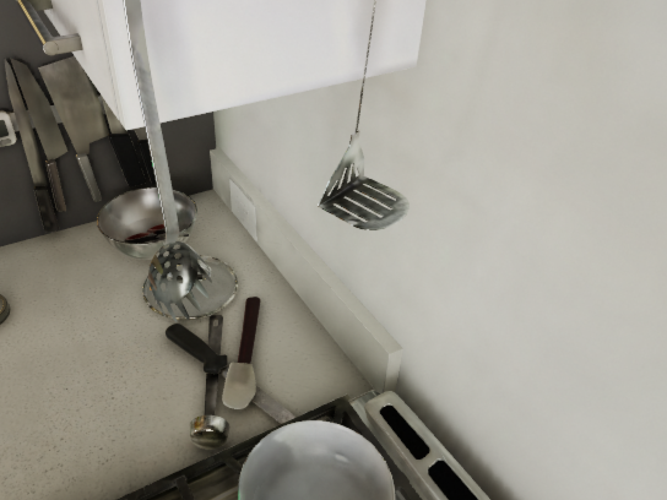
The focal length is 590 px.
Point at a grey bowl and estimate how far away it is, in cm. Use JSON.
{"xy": [316, 467], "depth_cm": 75.7}
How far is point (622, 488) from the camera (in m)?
0.555
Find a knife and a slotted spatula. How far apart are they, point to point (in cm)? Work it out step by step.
Knife: pixel (30, 141), depth ≈ 110.6 cm
Slotted spatula: pixel (335, 196), depth ≈ 61.4 cm
Gap across the image ≈ 54.0 cm
Depth gap = 110.6 - 61.4 = 49.2 cm
Distance = sqrt(gap across the image^2 + depth gap^2) = sqrt(54.0^2 + 49.2^2) = 73.1 cm
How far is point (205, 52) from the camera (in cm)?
51.8
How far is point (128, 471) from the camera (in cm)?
81.3
